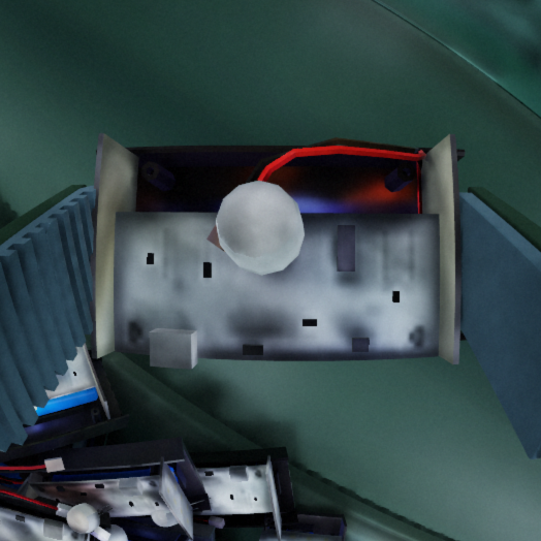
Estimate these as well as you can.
Prompt: Between the surface at (295, 170) and the white panel at pixel (394, 280), what's the distance?
Response: about 3.8 centimetres

Prompt: Let me check the distance from the surface at (66, 228) to the surface at (359, 262).
Response: about 5.4 centimetres

Prompt: In terms of distance to the camera, which is greater: the surface at (359, 262) or the surface at (17, 64)?
Response: the surface at (17, 64)

Prompt: Does the gap between the lens and the white panel at pixel (394, 280) exceed 5 centimetres? Yes or no?
Response: yes

Prompt: Please compare the surface at (295, 170) and the surface at (66, 228) and say which is nearer to the camera.
Response: the surface at (66, 228)

Prompt: Which sits further from the lens, the surface at (354, 308) or the surface at (469, 14)?
Response: the surface at (469, 14)

Prompt: How far is the surface at (454, 71) from where the picture was taken?
Response: about 23.3 centimetres

